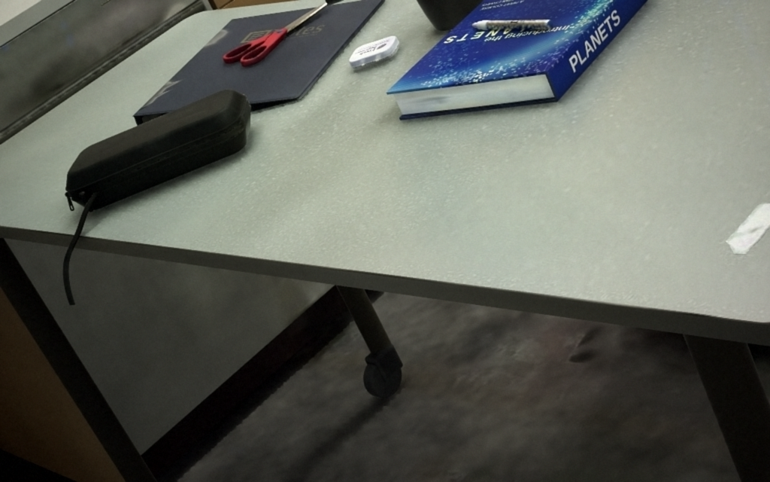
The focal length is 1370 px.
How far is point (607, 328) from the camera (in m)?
2.396
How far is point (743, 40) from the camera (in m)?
1.294
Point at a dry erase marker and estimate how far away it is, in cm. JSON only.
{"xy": [514, 24], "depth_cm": 147.0}
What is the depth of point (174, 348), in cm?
252.8
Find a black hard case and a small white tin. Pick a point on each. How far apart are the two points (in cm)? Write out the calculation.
Black hard case: at (101, 161), depth ≈ 162.8 cm
Small white tin: at (372, 55), depth ≈ 168.1 cm
Gap in the image plane ≈ 34.7 cm
Depth gap = 168.1 − 162.8 = 5.3 cm
Straight-line distance = √(gap in the image plane² + depth gap²) = √(34.7² + 5.3²) = 35.1 cm
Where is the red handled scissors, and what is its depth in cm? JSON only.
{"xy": [277, 38], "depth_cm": 187.0}
